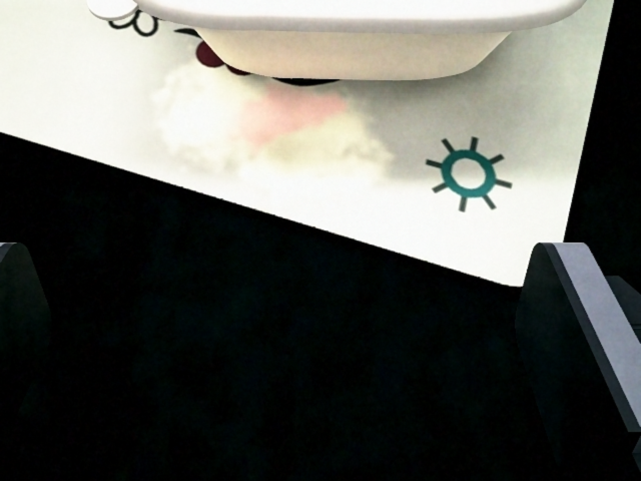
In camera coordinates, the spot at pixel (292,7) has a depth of 15 centimetres.
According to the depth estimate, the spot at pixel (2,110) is 20 centimetres from the camera.
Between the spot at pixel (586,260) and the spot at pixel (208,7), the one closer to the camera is the spot at pixel (586,260).
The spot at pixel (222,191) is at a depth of 19 centimetres.
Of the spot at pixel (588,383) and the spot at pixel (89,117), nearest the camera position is the spot at pixel (588,383).
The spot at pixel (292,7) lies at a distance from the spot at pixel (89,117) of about 8 centimetres.
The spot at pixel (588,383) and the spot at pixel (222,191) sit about 13 centimetres from each other.
